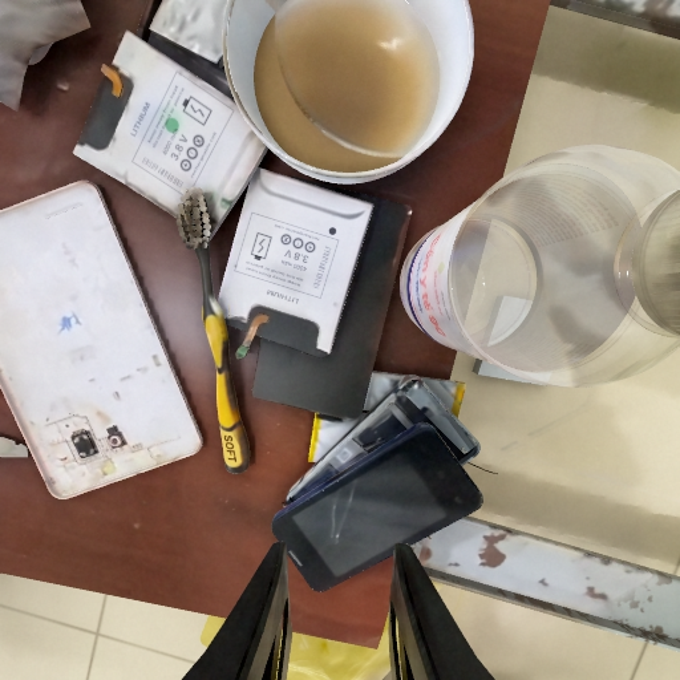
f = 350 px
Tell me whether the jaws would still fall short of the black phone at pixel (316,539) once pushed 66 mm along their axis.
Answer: Yep.
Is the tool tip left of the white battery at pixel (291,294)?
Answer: Nope.
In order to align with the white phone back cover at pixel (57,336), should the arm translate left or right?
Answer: left
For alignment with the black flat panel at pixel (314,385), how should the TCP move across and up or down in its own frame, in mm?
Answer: left by 16, down by 13
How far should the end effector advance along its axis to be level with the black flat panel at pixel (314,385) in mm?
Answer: 126
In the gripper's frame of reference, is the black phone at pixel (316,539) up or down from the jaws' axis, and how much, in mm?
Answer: down by 95
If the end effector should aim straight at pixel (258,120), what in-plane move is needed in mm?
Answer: left by 40, up by 132
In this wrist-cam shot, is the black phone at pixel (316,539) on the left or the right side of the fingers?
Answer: left
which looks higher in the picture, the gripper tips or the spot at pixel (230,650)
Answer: The gripper tips.
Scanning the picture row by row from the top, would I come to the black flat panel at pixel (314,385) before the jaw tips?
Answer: Yep.
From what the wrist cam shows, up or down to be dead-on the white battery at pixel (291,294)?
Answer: up
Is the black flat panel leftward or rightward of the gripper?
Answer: left
